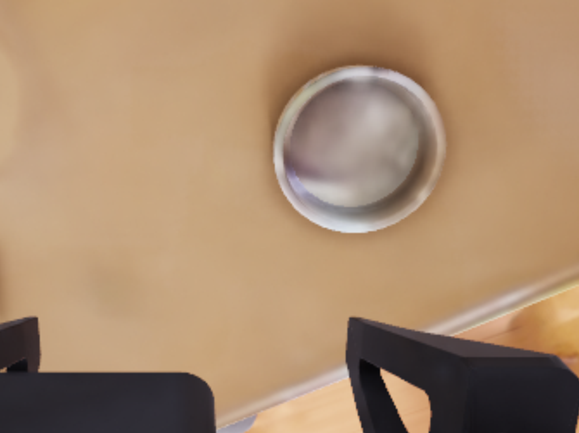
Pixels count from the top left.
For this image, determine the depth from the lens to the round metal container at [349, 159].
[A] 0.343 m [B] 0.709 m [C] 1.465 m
A
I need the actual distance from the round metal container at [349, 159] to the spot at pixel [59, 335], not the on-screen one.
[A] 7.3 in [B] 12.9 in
A
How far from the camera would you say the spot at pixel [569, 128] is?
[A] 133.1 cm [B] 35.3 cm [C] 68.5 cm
B
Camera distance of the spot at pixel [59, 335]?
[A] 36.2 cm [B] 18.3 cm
A
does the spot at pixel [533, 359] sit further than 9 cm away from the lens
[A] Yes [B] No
A
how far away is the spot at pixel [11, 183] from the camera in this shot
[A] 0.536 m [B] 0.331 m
B
